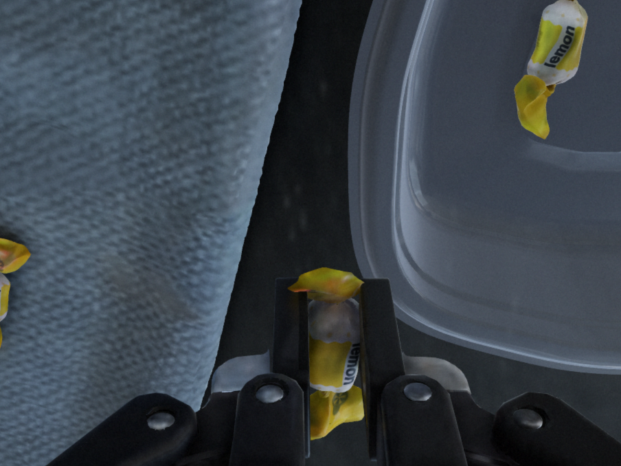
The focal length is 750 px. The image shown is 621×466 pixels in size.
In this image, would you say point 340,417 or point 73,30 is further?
point 73,30

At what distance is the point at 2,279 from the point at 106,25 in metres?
0.105

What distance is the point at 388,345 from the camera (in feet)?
0.491

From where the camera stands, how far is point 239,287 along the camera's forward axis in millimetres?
296

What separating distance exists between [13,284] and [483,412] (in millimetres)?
209

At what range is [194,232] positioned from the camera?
0.881 ft

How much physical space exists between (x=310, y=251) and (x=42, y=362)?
0.118m

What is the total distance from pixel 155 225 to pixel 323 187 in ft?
0.205

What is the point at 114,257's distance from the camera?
11.11 inches

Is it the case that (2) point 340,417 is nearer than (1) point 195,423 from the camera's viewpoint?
No

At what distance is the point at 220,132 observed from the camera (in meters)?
0.246

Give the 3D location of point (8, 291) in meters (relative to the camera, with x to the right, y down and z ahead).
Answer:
(-0.113, 0.022, 0.281)

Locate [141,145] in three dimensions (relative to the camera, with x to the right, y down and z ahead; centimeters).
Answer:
(-5.9, -3.0, 26.0)

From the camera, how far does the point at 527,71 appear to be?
0.248 metres

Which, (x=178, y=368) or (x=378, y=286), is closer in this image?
(x=378, y=286)

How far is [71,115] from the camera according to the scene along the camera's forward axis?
0.842ft

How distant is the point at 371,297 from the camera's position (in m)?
0.164
